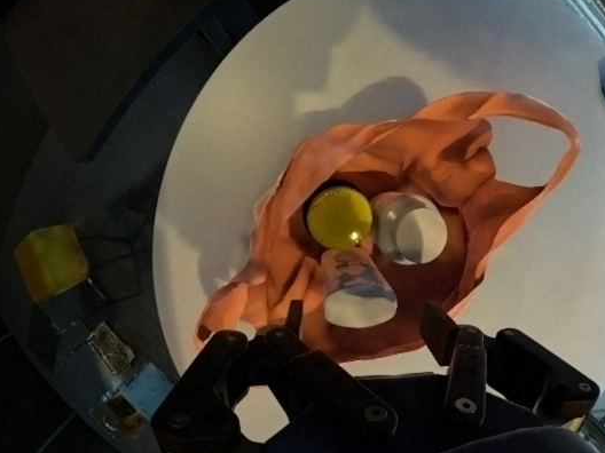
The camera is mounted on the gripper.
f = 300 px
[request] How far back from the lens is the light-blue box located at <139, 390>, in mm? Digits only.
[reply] 1317
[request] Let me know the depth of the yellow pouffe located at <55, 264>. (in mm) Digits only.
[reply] 1186
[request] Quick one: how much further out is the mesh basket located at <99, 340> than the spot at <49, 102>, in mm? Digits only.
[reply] 1170
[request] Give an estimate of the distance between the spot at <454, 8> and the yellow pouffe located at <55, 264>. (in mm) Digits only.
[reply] 1825
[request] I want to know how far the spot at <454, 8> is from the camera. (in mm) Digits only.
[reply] 246
